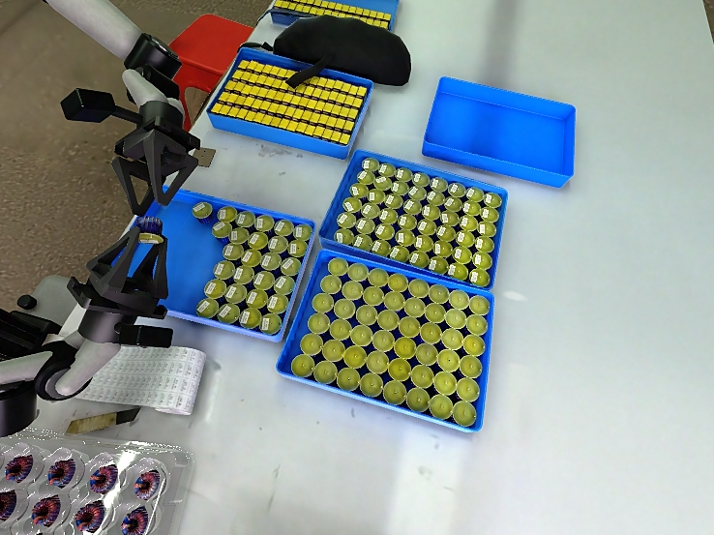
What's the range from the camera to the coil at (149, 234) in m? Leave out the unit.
0.492
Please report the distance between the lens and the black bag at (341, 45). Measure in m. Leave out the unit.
0.893
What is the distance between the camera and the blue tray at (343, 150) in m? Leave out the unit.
0.817
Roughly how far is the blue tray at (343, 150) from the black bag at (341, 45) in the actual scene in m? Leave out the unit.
0.265
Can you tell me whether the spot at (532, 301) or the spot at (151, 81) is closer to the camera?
spot at (151, 81)
